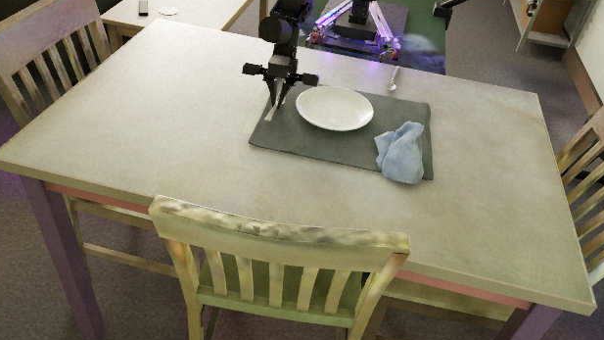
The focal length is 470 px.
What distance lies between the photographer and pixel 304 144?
1.109m

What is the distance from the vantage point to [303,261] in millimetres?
782

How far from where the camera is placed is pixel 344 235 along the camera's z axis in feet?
2.432

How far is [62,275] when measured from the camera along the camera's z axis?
1270 millimetres

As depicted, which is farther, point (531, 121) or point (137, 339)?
point (137, 339)

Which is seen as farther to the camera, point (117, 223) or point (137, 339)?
point (117, 223)

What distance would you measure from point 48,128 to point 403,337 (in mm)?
1249

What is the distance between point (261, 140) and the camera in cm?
110.5

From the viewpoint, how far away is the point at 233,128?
3.728 feet

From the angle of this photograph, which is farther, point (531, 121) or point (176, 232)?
point (531, 121)

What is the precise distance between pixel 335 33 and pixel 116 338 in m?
1.216

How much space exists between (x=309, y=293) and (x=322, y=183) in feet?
0.757

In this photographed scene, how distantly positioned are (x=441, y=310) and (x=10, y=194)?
170.9 centimetres

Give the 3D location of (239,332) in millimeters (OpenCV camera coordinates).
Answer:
(-206, 534, 1562)

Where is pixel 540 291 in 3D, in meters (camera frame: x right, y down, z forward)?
(0.431, 0.219, 0.858)

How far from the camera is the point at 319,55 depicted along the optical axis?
146.2cm

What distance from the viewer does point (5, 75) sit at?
1.121 metres
